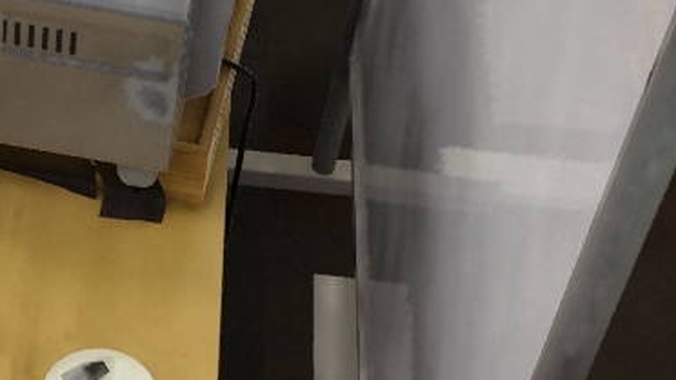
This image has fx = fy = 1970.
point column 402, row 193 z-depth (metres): 2.04
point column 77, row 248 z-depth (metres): 1.67
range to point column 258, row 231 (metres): 2.70
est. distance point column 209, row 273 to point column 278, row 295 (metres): 0.96
